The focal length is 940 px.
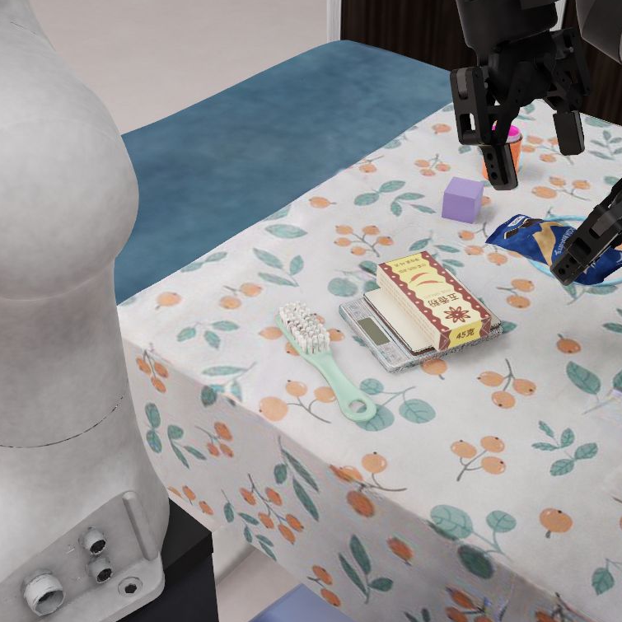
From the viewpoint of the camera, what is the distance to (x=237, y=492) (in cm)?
91.9

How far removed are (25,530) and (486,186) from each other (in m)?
0.716

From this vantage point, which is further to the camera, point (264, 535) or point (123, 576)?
point (264, 535)

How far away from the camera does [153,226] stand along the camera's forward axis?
3.474 feet

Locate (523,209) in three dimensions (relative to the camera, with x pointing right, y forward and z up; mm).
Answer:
(246, 1085, 118)

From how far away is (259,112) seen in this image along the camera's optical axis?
128.0cm

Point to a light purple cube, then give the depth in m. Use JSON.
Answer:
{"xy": [460, 192], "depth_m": 1.049}

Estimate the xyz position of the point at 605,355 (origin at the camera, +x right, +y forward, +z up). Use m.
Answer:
(0.278, 0.882, -0.042)

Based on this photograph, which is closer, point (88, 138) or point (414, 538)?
point (88, 138)

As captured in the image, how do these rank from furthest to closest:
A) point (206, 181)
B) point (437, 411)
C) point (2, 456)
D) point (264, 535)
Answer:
1. point (206, 181)
2. point (264, 535)
3. point (437, 411)
4. point (2, 456)

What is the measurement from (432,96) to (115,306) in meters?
0.844

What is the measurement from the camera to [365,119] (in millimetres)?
1264

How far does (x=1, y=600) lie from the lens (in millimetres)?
602

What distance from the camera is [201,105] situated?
1.297 metres

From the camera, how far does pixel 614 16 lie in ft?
1.721

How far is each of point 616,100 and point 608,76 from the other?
0.049m

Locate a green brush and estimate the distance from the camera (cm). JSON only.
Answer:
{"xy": [317, 353], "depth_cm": 87.7}

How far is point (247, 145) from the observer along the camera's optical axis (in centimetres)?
120.8

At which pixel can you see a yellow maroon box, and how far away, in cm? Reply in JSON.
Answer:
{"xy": [407, 282], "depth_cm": 90.8}

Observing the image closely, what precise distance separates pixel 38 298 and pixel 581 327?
60.7cm
